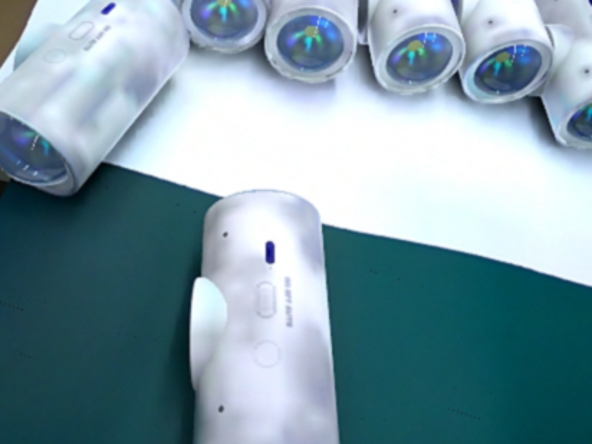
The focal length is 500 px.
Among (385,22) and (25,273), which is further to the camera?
(385,22)

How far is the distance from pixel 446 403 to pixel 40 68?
211mm

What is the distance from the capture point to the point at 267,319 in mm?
161

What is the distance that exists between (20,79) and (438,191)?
0.201m

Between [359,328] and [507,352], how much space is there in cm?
7.0

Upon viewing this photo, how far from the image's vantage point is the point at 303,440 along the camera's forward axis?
5.71 inches

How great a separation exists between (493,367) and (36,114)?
214 mm

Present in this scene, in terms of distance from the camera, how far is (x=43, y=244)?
0.671ft

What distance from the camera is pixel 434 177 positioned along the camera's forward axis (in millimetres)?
275

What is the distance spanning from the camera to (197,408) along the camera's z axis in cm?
15.9

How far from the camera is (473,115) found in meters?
0.307

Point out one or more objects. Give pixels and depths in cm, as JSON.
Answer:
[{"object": "white cylinder", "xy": [266, 312], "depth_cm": 16.2}]

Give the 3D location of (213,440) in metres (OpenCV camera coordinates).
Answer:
(-0.025, 0.065, 0.146)

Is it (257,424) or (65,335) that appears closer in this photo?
(257,424)

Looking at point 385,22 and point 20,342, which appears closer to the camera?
point 20,342

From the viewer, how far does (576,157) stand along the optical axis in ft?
1.015

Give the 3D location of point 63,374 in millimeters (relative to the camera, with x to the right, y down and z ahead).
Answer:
(-87, 57, 181)

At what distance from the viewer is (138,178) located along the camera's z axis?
0.232 meters
